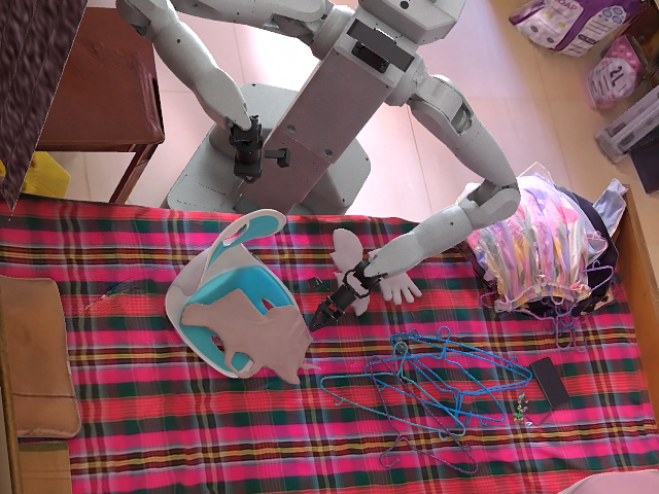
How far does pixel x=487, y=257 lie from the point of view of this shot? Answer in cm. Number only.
449
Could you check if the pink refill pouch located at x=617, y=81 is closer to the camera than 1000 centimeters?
yes
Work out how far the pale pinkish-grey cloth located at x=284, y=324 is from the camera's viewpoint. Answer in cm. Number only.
423
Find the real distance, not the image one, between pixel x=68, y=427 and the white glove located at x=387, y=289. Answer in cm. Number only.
107
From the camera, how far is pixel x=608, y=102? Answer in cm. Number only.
573
